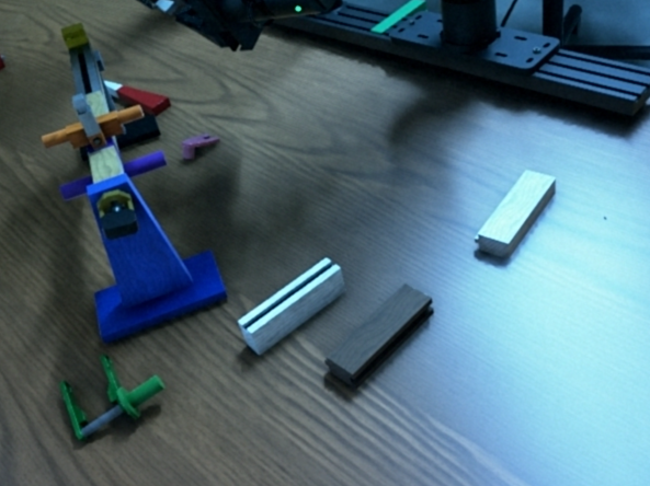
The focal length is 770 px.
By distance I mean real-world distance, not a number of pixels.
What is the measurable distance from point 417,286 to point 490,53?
32.9cm

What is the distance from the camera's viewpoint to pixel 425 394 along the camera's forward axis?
0.61 meters

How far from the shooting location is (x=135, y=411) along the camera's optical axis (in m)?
0.64

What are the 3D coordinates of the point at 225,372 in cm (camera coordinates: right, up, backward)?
(-8.5, -11.1, -66.3)

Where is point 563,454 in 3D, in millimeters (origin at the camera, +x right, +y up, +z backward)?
(169, -150, -551)

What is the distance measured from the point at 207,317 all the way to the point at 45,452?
0.581 ft

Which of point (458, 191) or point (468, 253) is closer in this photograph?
point (468, 253)

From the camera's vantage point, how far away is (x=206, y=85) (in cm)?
103.2

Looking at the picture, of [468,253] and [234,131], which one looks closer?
[468,253]

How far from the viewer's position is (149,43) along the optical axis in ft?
3.80

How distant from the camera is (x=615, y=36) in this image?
2.31 meters

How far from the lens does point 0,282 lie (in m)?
0.81

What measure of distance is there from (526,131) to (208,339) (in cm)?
40.5

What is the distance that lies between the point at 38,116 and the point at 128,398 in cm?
56.7

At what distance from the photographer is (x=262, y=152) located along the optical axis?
89.4 cm

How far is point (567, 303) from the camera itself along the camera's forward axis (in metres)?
0.65

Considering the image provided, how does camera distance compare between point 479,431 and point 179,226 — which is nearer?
point 479,431
